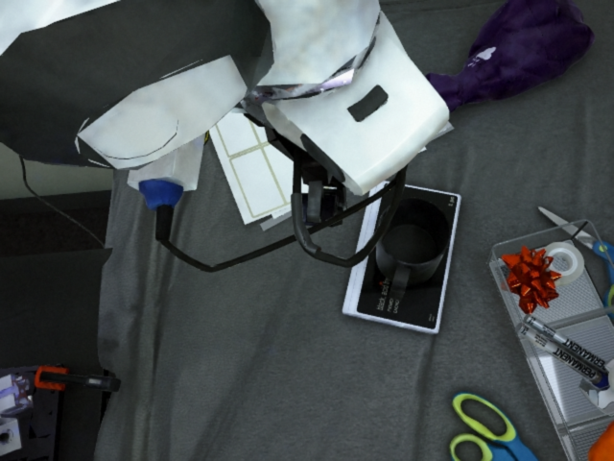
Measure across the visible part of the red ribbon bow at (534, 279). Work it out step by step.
Actual size ≈ 6.1 cm
Endpoints: (521, 248), (542, 296)
Size in pixels = √((542 - 521)² + (296 - 248)²) = 52 px
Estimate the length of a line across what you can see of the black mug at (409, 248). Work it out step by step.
Actual size ≈ 10.3 cm
Endpoints: (392, 282), (434, 204)
Size in pixels = √((434 - 392)² + (282 - 204)²) = 89 px
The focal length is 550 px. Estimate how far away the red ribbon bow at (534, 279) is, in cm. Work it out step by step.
Depth = focal length × actual size / size in pixels = 550 × 6.1 / 52 = 64.5 cm
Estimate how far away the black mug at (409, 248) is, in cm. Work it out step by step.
Depth = focal length × actual size / size in pixels = 550 × 10.3 / 89 = 63.7 cm
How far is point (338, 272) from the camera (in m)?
0.738
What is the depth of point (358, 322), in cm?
71.2
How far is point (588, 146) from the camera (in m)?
0.771
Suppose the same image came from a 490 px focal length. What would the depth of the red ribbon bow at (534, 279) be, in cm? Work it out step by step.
Depth = focal length × actual size / size in pixels = 490 × 6.1 / 52 = 57.5 cm
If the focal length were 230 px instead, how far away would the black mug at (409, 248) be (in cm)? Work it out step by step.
Depth = focal length × actual size / size in pixels = 230 × 10.3 / 89 = 26.6 cm
